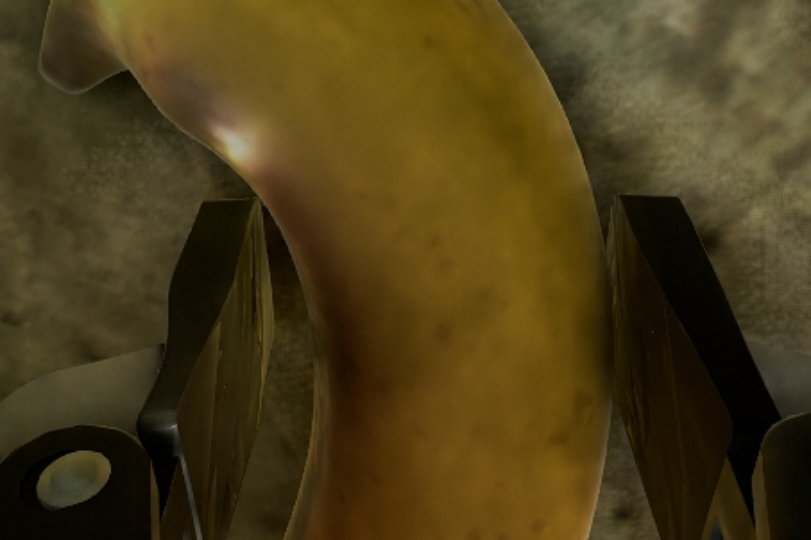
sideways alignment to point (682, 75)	right 30 millimetres
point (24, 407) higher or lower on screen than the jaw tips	lower
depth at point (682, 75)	106 millimetres
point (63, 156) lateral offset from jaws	left 50 millimetres
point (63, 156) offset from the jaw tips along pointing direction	13 millimetres
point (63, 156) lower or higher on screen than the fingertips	higher
